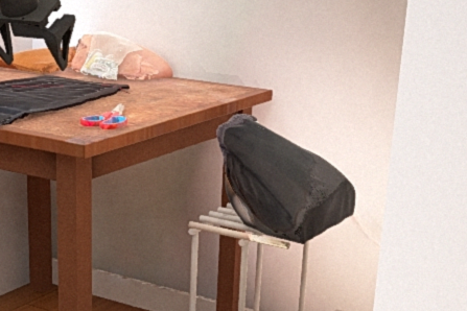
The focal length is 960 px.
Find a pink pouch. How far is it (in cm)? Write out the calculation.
Pixel: (133, 66)
Edges: (123, 60), (169, 64)
Span in pixels = √((169 - 123)² + (64 - 60)²) = 46 px
True span ≈ 10.6 cm
Depth = focal length · true span / span in pixels = 960 · 10.6 / 46 = 221.2 cm
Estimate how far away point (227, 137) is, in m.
1.731
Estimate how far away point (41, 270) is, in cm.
241.5
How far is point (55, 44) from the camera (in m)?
1.350
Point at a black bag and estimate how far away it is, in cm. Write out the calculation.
Pixel: (294, 209)
Edges: (222, 154), (338, 224)
Span in pixels = √((338 - 222)² + (224 - 154)²) = 135 px
True span ≈ 24.5 cm
Depth = focal length · true span / span in pixels = 960 · 24.5 / 135 = 174.2 cm
